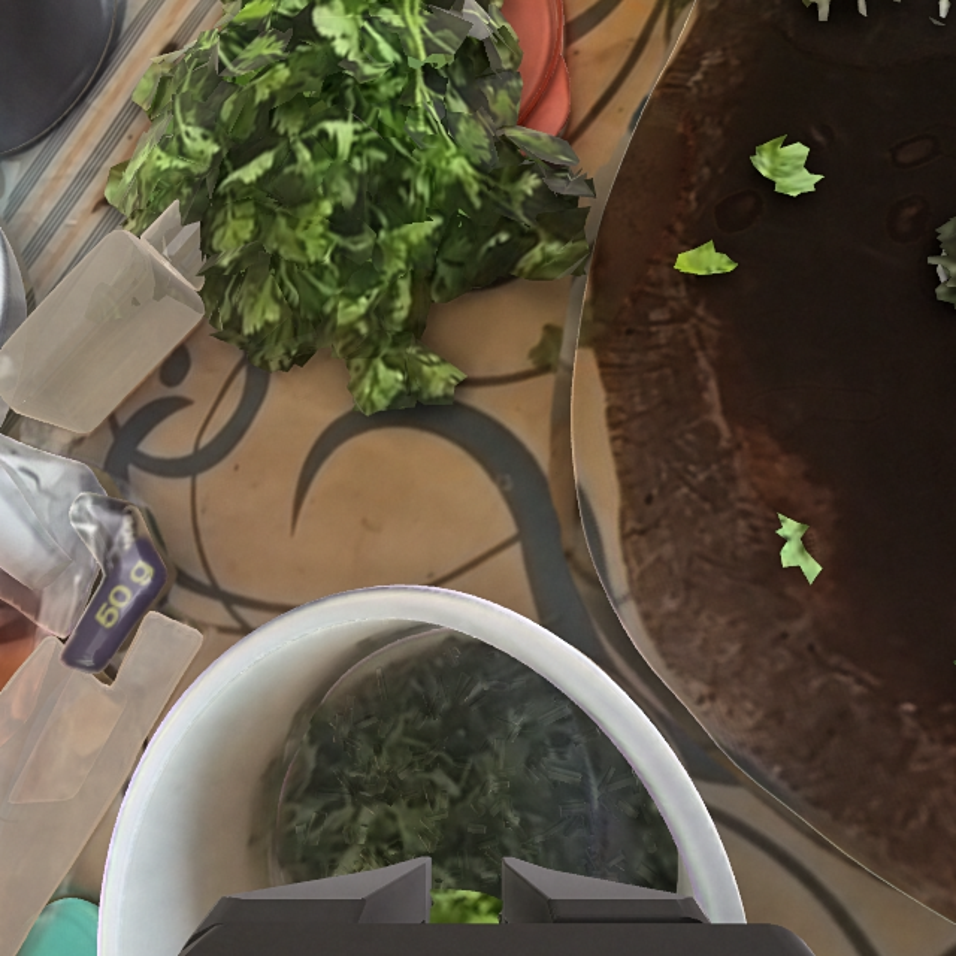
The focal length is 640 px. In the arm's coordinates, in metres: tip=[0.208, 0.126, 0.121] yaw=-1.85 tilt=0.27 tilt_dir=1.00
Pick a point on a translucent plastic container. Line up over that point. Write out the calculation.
Translucent plastic container: at (76, 339)
Going straight down, the gripper lands at: (521, 800)
Error right in the picture ≈ -0.187 m
Error up in the picture ≈ 0.170 m
Picture right, in the arm's axes = (cos(yaw), sin(yaw)) = (cos(-1.85), sin(-1.85)) = (-0.276, -0.961)
Picture up, in the arm's axes = (-sin(yaw), cos(yaw)) = (0.961, -0.276)
Move = error right × picture right + error up × picture up = -0.187 × (-0.276, -0.961) + 0.170 × (0.961, -0.276) = (0.215, 0.133) m
Target = tip + move = (0.208, 0.126) + (0.215, 0.133) = (0.423, 0.259) m
Length of the move = √(0.215² + 0.133²) = 0.253 m
Lined up before moving (within 0.02 m)? 0.253 ≥ 0.02, so no
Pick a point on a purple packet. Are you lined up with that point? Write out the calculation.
Purple packet: at (133, 590)
Going straight down, the gripper lands at: (521, 800)
Error right in the picture ≈ -0.151 m
Error up in the picture ≈ 0.065 m
Picture right, in the arm's axes = (cos(yaw), sin(yaw)) = (cos(-1.85), sin(-1.85)) = (-0.276, -0.961)
Picture up, in the arm's axes = (-sin(yaw), cos(yaw)) = (0.961, -0.276)
Move = error right × picture right + error up × picture up = -0.151 × (-0.276, -0.961) + 0.065 × (0.961, -0.276) = (0.104, 0.127) m
Target = tip + move = (0.208, 0.126) + (0.104, 0.127) = (0.312, 0.253) m
Length of the move = √(0.104² + 0.127²) = 0.164 m
Lined up (within 0.02 m)? 0.164 ≥ 0.02, so no
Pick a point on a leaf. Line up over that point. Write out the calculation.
Leaf: at (774, 157)
Going straight down, the gripper lands at: (521, 800)
Error right in the picture ≈ 0.088 m
Error up in the picture ≈ 0.207 m
Picture right, in the arm's axes = (cos(yaw), sin(yaw)) = (cos(-1.85), sin(-1.85)) = (-0.276, -0.961)
Picture up, in the arm's axes = (-sin(yaw), cos(yaw)) = (0.961, -0.276)
Move = error right × picture right + error up × picture up = 0.088 × (-0.276, -0.961) + 0.207 × (0.961, -0.276) = (0.175, -0.142) m
Target = tip + move = (0.208, 0.126) + (0.175, -0.142) = (0.383, -0.016) m
Length of the move = √(0.175² + (-0.142)²) = 0.225 m
Lined up before moving (within 0.02 m)? 0.225 ≥ 0.02, so no
